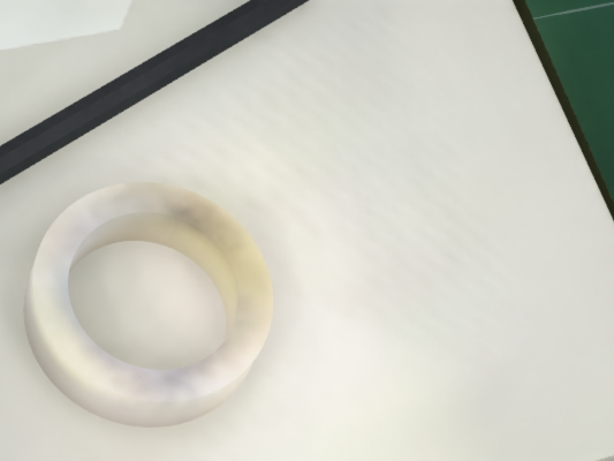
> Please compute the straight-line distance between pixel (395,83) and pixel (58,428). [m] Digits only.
0.198
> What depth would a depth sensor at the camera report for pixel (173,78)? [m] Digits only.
0.871
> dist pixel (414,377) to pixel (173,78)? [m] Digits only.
0.141
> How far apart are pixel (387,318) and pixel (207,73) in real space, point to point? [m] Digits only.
0.116
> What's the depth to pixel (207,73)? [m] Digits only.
0.885
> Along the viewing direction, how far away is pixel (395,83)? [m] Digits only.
0.904
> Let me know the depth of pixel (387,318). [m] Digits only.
0.855
